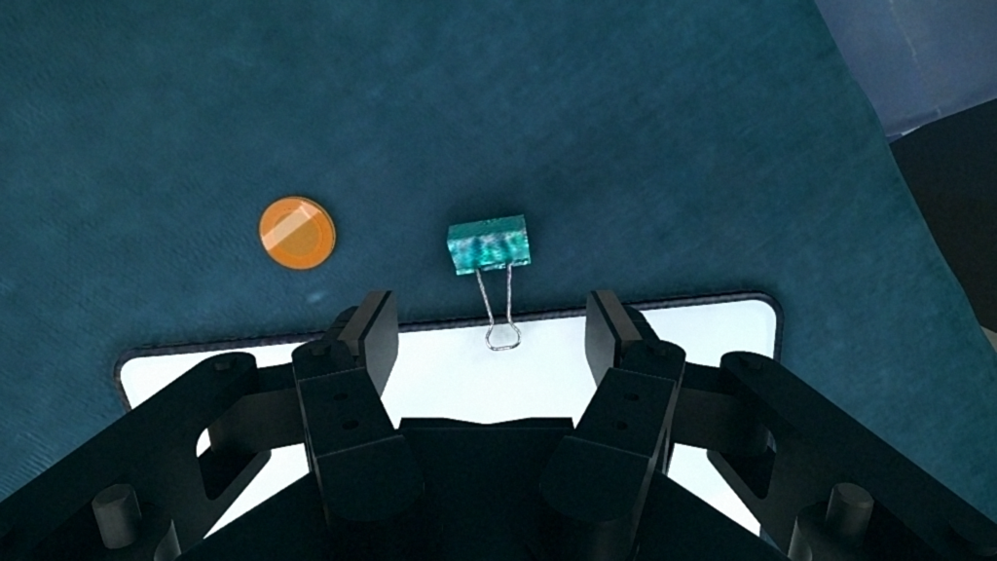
**Question:** Determine how far the end effector tips are from the teal binder clip. Reply in plain English.
**Answer:** Distance from the fingertips to the teal binder clip: 2.5 in.

**Question:** gripper pushed 1.1 in where it points... still short of the orange disc? Answer yes or no.
**Answer:** yes

**Question:** As seen by the hand camera, should the hand move up or down to line up on the orange disc? Use a full sentence.
**Answer:** In the wrist camera frame, the gripper points at the orange disc by going up.

**Question:** Sideways adjustment for pixel 250,488? Use a full sentence.
**Answer:** The arm's lateral step to align the jaws with pixel 250,488 is 4.8 in to the left.

**Question:** By how much should the gripper move forward to bring its tips level with pixel 691,461? Use a full sentence.
**Answer:** In the pointing direction, the distance still to close between the jaws and pixel 691,461 is 2.7 in.

**Question:** How far across, left or right, is the orange disc from the jaws? Use a full sentence.
**Answer:** Laterally, the orange disc lies away from the gripper tips by 3.3 in to the left.

